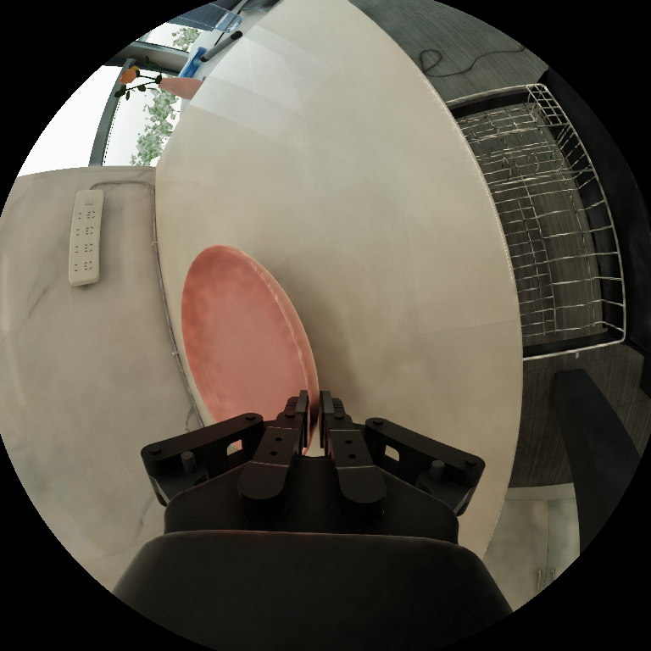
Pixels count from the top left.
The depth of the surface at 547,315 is 590 mm.
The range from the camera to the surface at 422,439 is 85 mm.
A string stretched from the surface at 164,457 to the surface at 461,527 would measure 262 mm.
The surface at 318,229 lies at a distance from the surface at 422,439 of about 159 mm.
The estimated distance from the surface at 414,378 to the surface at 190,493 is 148 mm.
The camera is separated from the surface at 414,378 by 155 mm.
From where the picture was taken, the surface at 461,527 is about 146 mm away.
